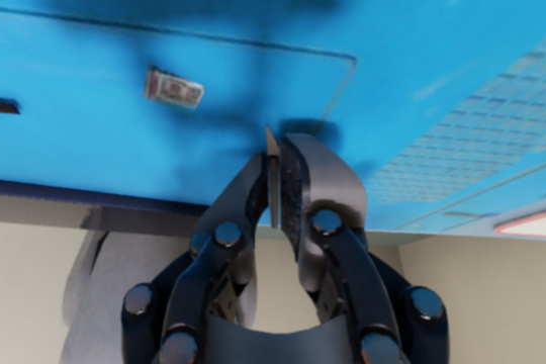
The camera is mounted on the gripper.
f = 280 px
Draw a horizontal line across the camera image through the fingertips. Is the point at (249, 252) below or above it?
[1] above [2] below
2
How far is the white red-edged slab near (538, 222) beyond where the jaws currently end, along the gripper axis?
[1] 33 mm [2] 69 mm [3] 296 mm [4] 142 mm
1
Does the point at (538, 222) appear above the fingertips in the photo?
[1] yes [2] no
2
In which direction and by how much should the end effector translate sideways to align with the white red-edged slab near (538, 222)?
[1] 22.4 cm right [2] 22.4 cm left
1
